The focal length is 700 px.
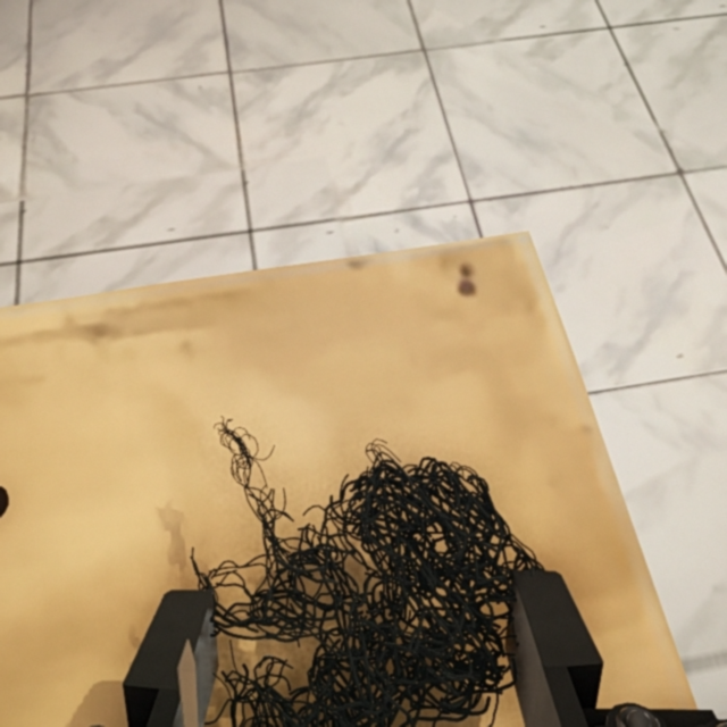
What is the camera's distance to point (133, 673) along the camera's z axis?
3.61 inches

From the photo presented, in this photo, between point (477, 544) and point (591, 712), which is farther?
point (477, 544)

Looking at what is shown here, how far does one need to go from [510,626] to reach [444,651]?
0.042 feet

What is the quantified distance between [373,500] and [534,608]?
2.9 centimetres

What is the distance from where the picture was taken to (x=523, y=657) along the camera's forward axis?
3.90 inches

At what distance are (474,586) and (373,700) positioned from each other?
2.1 centimetres

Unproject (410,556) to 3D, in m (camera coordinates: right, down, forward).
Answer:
(0.007, 0.030, 0.108)

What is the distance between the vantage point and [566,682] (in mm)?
86

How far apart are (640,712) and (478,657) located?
0.028 m

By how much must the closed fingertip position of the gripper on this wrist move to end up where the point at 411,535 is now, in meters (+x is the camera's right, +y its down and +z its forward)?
(0.008, -0.013, 0.003)

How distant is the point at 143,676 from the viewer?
0.091 m

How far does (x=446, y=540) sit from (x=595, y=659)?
2.9cm

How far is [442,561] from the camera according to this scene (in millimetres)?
105

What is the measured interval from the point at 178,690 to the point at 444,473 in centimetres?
5.1

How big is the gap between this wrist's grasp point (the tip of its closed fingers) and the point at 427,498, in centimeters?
2.2

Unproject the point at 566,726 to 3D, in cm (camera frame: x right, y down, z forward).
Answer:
(2.3, 4.2, 8.0)

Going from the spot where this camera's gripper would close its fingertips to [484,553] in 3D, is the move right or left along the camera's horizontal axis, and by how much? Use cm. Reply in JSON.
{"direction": "right", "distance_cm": 1.9}

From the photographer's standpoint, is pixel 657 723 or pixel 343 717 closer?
pixel 657 723

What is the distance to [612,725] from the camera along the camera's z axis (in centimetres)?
8.0

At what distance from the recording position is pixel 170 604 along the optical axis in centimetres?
10.4

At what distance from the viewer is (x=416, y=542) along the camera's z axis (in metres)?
0.108

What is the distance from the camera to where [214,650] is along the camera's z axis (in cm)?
10.9

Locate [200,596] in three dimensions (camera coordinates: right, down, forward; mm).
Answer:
(-25, 35, 106)
